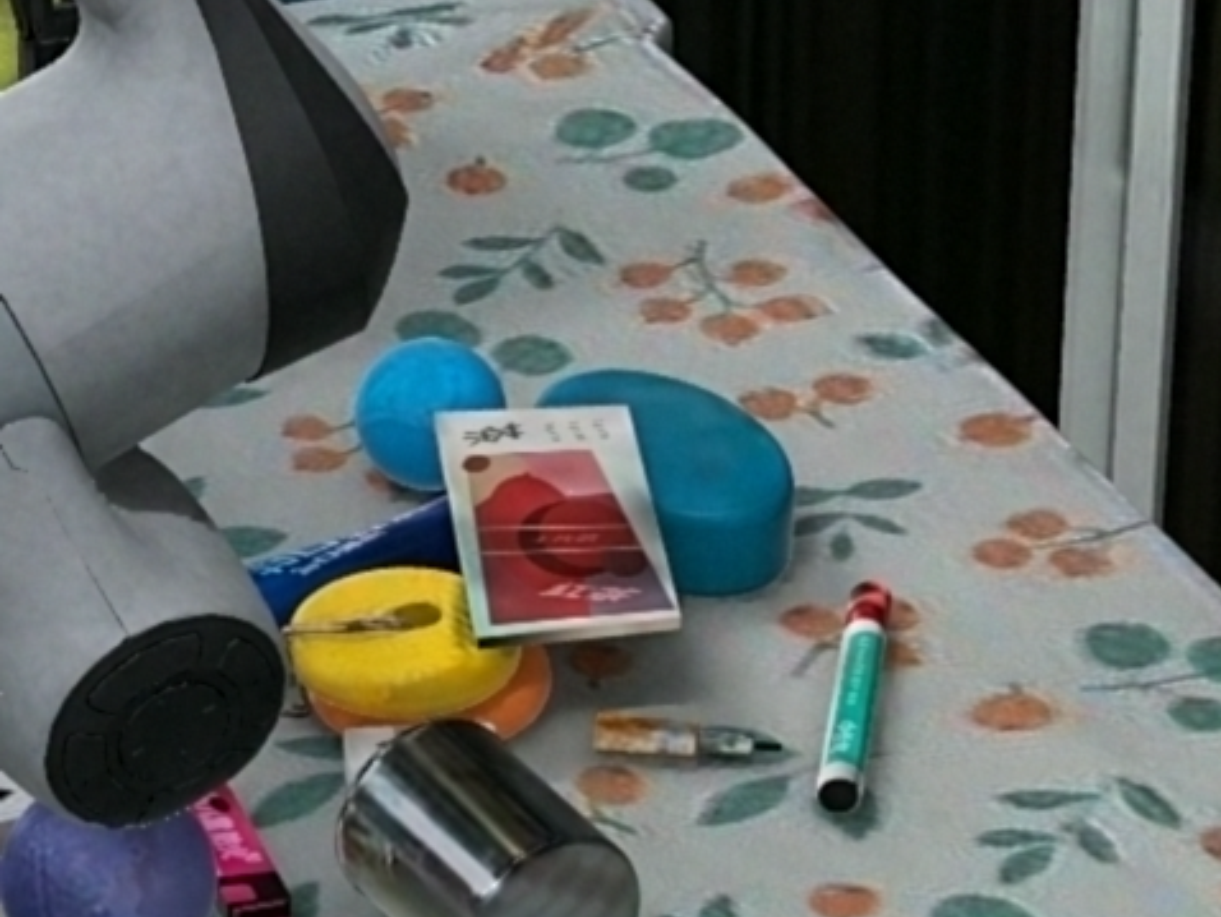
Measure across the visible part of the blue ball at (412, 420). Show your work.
True span ≈ 5.3 cm
Opposite edges: (377, 467), (469, 347)
Span in the image = √((469 - 377)² + (467 - 347)²) = 151 px
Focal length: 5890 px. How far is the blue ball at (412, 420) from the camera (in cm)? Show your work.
Depth = focal length × true span / span in the image = 5890 × 5.3 / 151 = 206.7 cm
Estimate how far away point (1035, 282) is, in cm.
306.9
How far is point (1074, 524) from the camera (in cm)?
205.8
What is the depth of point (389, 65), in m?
2.36
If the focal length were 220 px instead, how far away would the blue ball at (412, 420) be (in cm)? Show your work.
Depth = focal length × true span / span in the image = 220 × 5.3 / 151 = 7.7 cm
